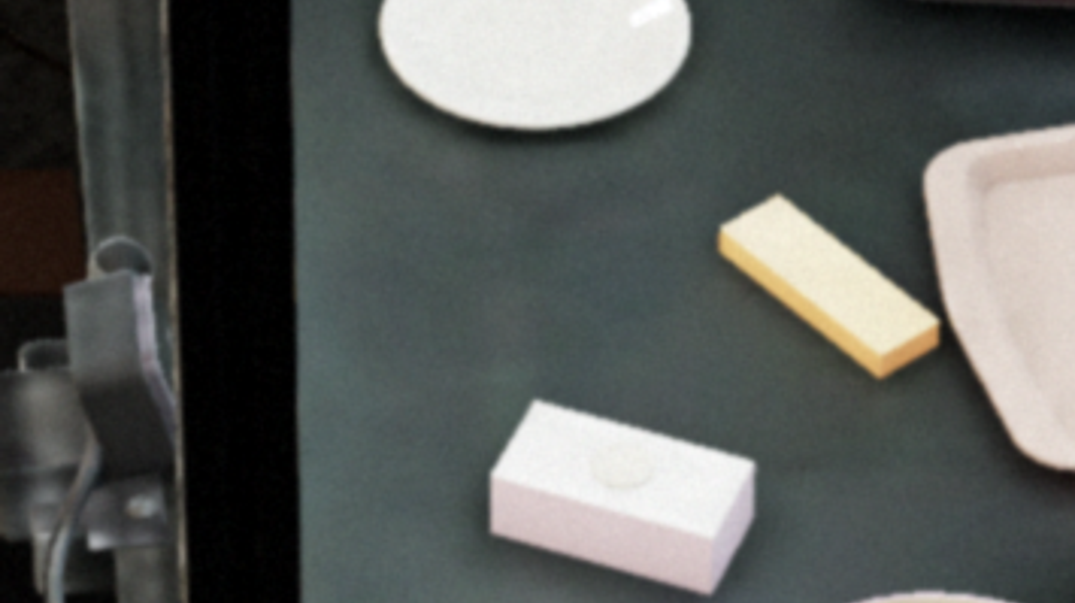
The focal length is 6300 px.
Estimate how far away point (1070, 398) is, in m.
1.904
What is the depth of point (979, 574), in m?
1.850
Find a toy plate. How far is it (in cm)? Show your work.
Pixel: (555, 59)
Opposite edges: (379, 27), (689, 27)
Size in the image = 689 - 379 = 310 px
Real size ~ 9.9 cm
Depth = focal length * real size / size in the image = 6300 * 9.9 / 310 = 201.2 cm
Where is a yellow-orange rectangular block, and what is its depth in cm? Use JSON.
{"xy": [882, 334], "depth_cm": 191.1}
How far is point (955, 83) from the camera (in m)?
2.016
